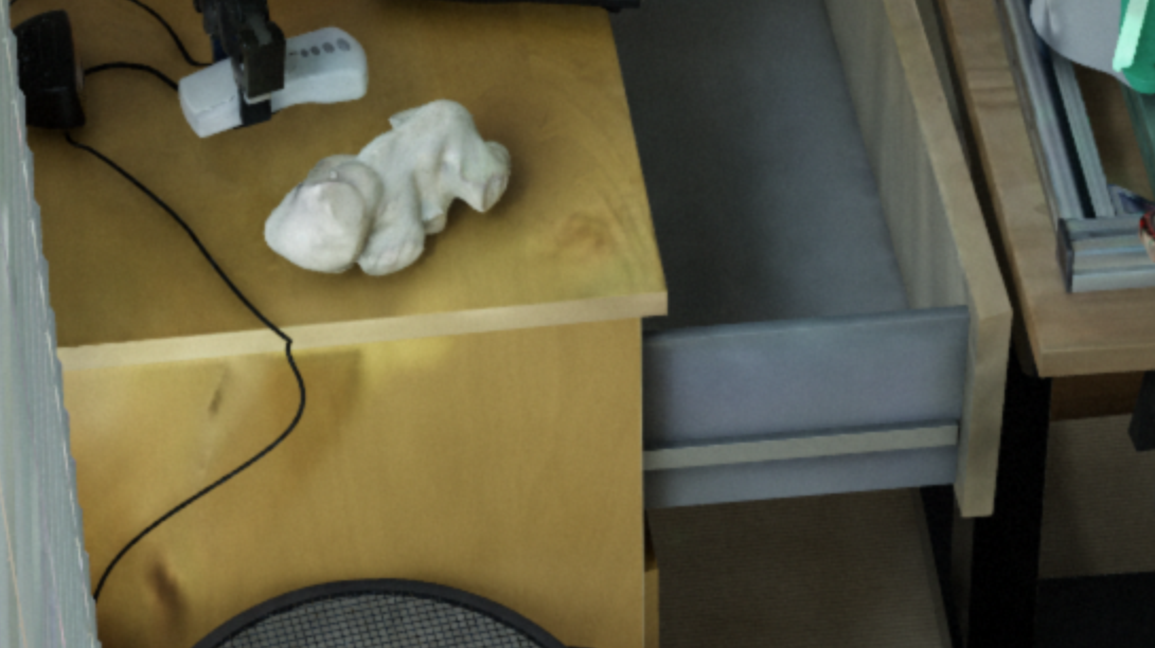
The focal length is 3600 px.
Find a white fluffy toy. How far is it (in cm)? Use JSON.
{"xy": [382, 202], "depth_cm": 249.2}
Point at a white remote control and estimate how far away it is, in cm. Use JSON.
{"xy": [321, 54], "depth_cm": 252.7}
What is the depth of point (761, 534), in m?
3.36
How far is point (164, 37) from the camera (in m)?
2.73
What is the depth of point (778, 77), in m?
3.03
